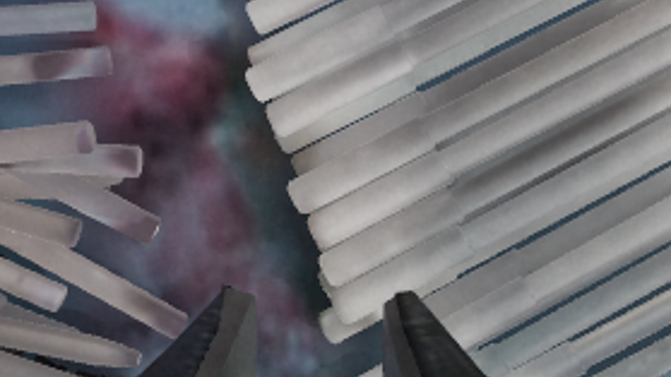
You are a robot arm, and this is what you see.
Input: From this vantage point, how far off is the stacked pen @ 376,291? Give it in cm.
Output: 27.4cm
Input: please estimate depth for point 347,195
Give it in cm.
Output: 27.8cm
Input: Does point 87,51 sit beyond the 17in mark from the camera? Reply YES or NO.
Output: NO
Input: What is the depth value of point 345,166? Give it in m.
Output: 0.269m
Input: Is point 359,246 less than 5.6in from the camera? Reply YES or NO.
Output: NO
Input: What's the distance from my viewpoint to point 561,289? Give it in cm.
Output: 27.4cm
